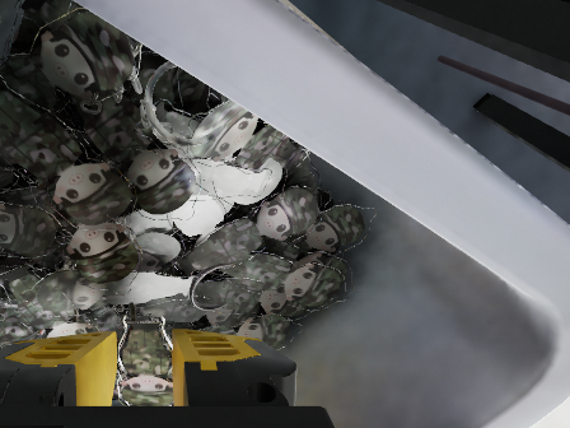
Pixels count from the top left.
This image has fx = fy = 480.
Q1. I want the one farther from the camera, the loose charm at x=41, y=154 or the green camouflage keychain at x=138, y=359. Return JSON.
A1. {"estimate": "green camouflage keychain"}

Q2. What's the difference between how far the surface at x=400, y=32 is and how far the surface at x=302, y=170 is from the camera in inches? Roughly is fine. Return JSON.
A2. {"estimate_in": 31}

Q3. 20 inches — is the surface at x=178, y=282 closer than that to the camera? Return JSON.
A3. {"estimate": true}

